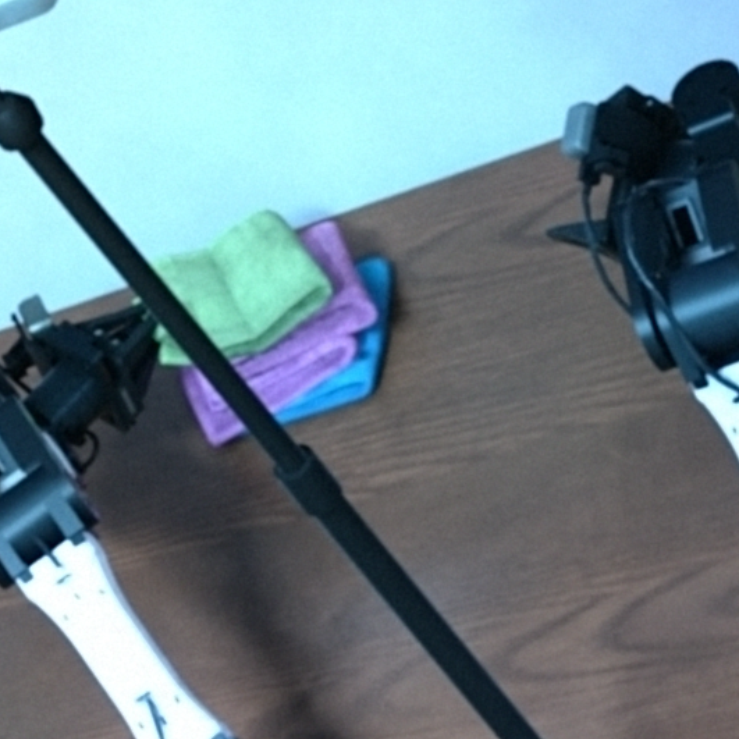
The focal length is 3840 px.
### Is it the spot at pixel (702, 138) or the purple folded cloth seen at (276, 380) that's closer to the camera?
(A) the spot at pixel (702, 138)
(B) the purple folded cloth seen at (276, 380)
(A) the spot at pixel (702, 138)

### how far away is the spot at pixel (558, 315) from the camera in this shot
(A) 1.36 m
(B) 2.11 m
(C) 3.26 m
(C) 3.26 m

### distance camera the spot at pixel (343, 121)
(A) 3.39 m
(B) 6.37 m
(A) 3.39 m

### What's the camera depth reading for the spot at pixel (272, 163)?
(A) 3.43 m
(B) 2.01 m
(C) 1.18 m
(D) 5.86 m
(A) 3.43 m

### The spot at pixel (684, 146) is less than 1.4 m from camera, true?
(A) No
(B) Yes
(A) No

